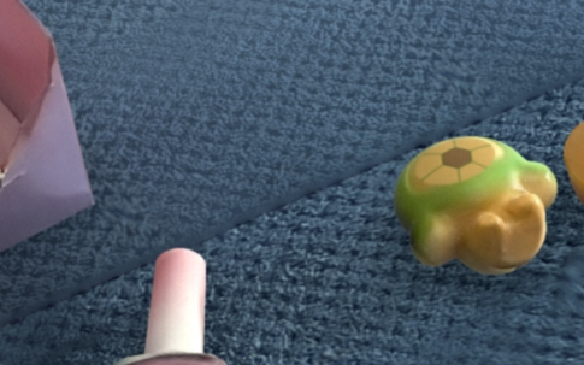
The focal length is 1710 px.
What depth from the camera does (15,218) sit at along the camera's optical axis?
532 mm

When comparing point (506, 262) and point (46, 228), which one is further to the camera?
point (46, 228)

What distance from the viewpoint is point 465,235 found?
505 mm

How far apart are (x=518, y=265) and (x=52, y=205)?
147mm

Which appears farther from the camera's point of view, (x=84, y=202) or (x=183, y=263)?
(x=84, y=202)

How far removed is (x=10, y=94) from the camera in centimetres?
57.5

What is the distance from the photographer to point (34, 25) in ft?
1.661

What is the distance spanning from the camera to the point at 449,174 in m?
0.512

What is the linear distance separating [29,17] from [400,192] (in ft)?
0.402

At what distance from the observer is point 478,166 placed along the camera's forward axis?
51.3 cm

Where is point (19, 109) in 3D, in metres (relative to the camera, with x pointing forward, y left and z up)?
(0.573, 0.091, 0.025)

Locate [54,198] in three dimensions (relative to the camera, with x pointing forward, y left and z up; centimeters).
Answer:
(53.7, 7.4, -0.5)

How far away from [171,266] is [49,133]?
0.185 feet

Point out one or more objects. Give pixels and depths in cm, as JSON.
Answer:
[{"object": "purple nail polish bottle", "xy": [177, 360], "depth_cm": 47.9}]

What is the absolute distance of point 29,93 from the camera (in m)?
0.551

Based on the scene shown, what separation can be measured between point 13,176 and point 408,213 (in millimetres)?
120

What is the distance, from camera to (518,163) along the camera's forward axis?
20.42 inches

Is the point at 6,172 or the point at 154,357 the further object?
the point at 6,172
